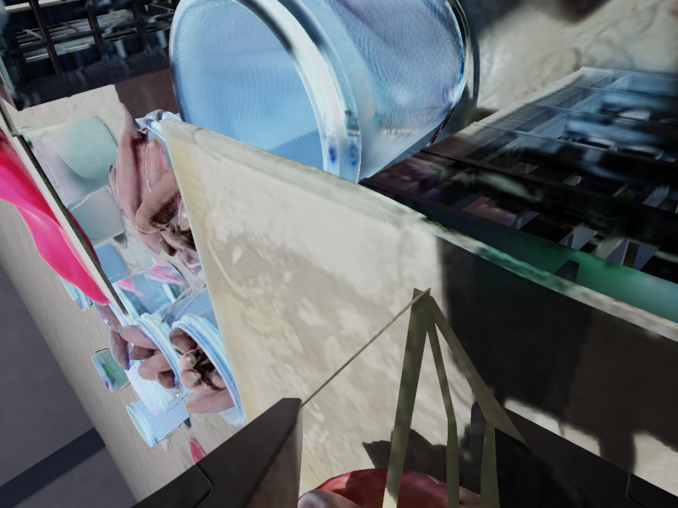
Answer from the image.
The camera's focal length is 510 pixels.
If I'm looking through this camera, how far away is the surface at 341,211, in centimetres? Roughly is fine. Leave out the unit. 18
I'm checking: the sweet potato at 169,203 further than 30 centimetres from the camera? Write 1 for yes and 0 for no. 1
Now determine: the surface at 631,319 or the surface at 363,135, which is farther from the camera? surface at 363,135
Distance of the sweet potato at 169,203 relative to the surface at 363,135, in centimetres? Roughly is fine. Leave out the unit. 27
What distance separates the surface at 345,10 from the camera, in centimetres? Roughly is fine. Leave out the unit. 38
